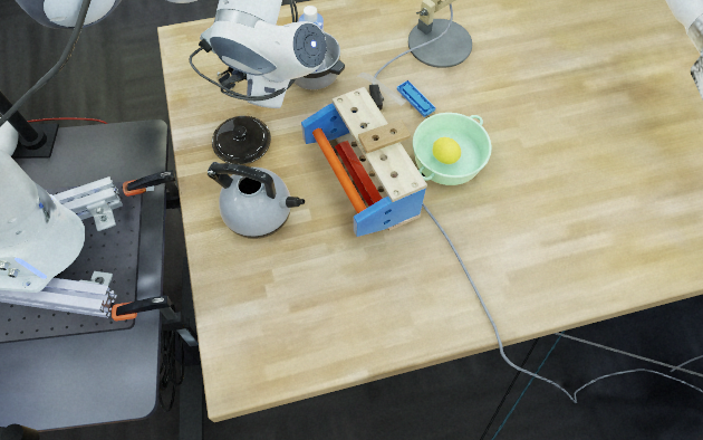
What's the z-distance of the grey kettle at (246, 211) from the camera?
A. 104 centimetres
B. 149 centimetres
A
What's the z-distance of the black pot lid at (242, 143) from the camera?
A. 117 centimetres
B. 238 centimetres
A
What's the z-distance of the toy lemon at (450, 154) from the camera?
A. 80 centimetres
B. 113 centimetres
B
